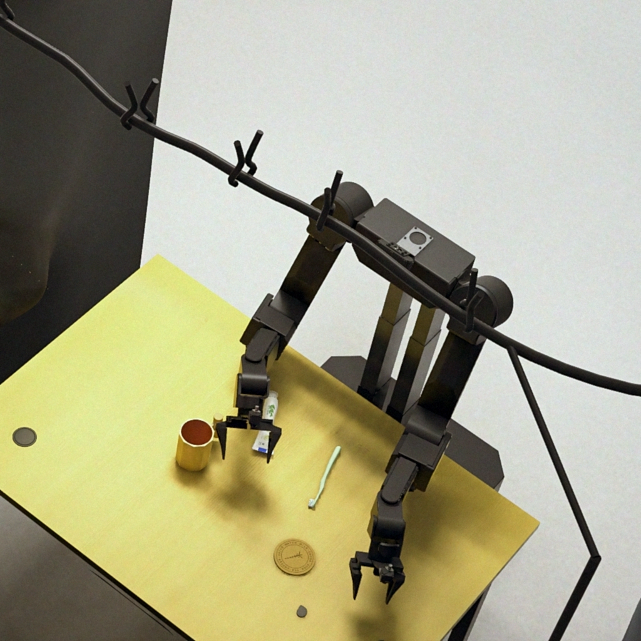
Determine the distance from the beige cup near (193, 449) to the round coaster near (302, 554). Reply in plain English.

It comes to 1 ft.

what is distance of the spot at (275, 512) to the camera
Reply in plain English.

Roughly 14 ft.

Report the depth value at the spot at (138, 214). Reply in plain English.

17 ft from the camera.

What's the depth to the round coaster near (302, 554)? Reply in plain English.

Somewhere near 14 ft.

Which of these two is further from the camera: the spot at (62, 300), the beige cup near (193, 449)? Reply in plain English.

The spot at (62, 300) is further away.

